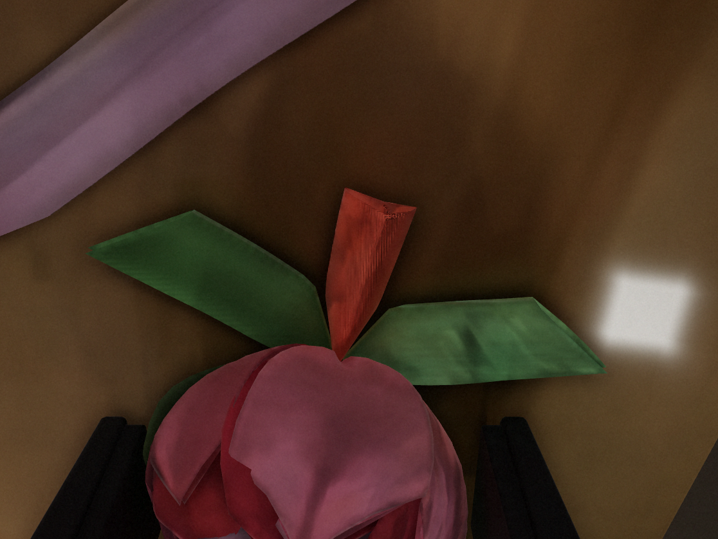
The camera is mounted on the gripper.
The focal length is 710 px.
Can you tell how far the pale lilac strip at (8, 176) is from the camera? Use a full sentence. From where the picture was taken, the pale lilac strip at (8, 176) is about 11.1 cm away.
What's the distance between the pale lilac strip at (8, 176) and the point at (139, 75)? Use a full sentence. The estimated distance from the point at (139, 75) to the pale lilac strip at (8, 176) is 2.7 cm.
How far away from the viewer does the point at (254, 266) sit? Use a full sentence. Measured from the camera, the point at (254, 266) is 10.7 cm away.
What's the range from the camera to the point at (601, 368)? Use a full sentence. In camera coordinates, the point at (601, 368) has a depth of 10.2 cm.
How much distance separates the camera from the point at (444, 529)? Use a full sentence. From the viewpoint of this photo, the point at (444, 529) is 9.4 cm away.
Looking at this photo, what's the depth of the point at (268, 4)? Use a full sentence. The estimated depth of the point at (268, 4) from the camera is 10.0 cm.
